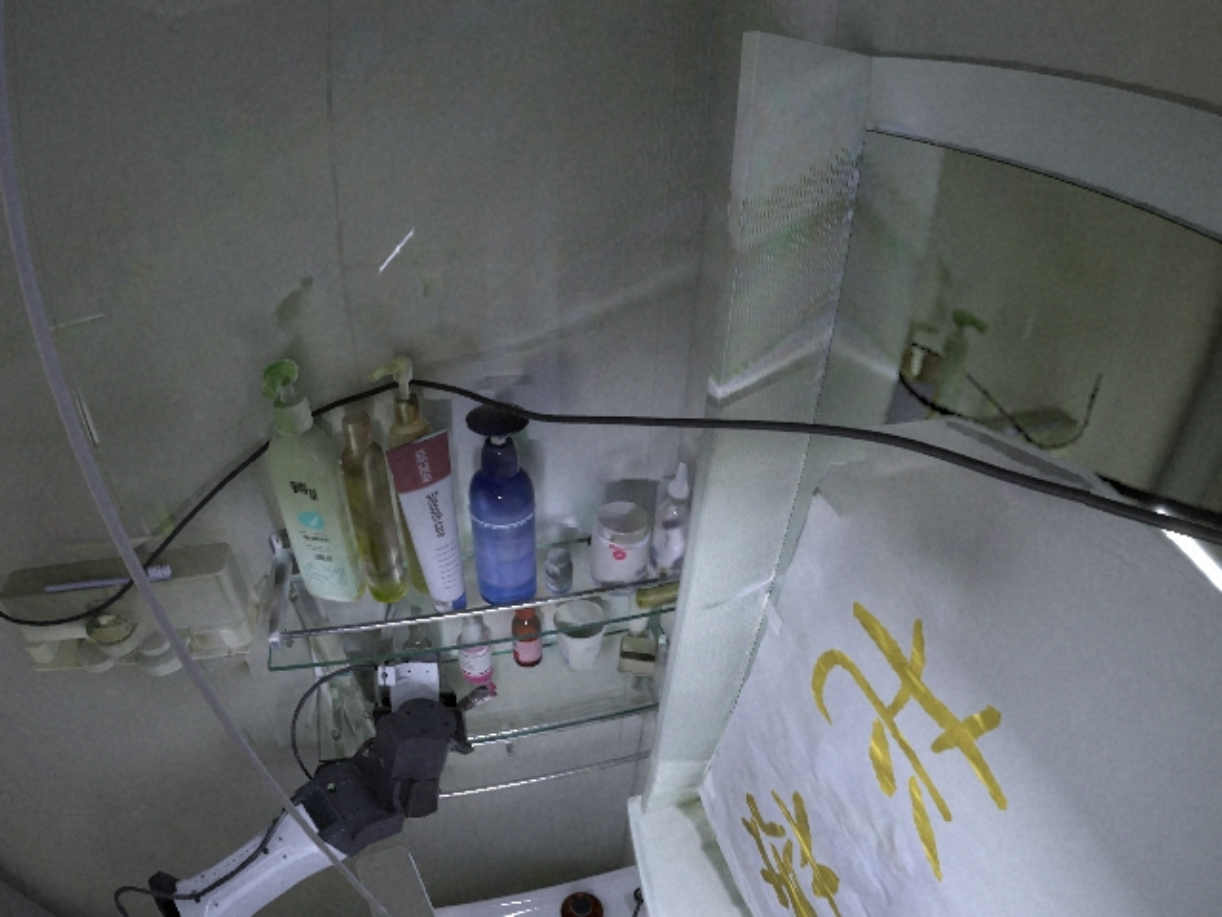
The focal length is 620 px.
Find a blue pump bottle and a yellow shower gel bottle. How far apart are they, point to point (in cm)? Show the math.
Blue pump bottle: pixel (493, 501), depth ≈ 55.2 cm
Yellow shower gel bottle: pixel (377, 509), depth ≈ 55.4 cm
Gap in the image plane ≈ 11.4 cm
Depth gap = 55.4 − 55.2 = 0.2 cm
Straight-line distance = √(gap in the image plane² + depth gap²) = √(11.4² + 0.2²) = 11.4 cm
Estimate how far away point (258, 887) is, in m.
0.404
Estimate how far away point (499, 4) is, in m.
0.416
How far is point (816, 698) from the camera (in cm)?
46.7
